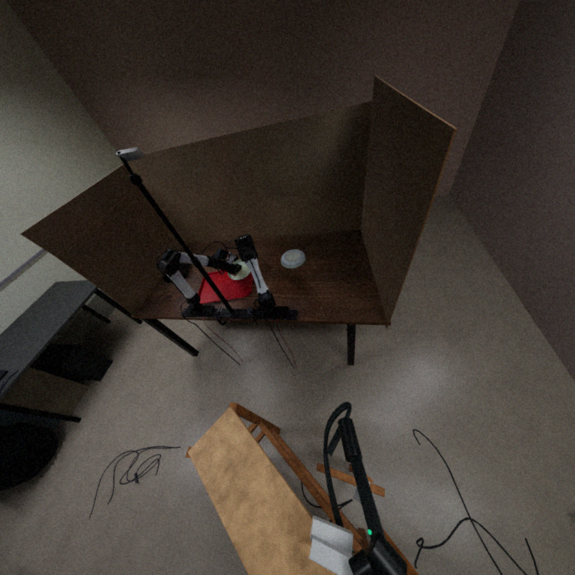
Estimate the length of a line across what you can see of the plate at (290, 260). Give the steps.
True size ≈ 17.4 cm
Edge pixels: (281, 258), (305, 258)
Size in the image = 305 - 281 = 24 px
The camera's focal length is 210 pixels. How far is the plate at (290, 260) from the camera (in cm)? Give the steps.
Depth = focal length · true size / size in the image = 210 · 17.4 / 24 = 152.2 cm
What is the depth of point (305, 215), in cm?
160.9
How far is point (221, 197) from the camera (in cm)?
160.3
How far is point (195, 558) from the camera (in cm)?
124.0
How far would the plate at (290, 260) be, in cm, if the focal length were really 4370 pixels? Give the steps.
Depth = focal length · true size / size in the image = 4370 · 17.4 / 24 = 3168.2 cm
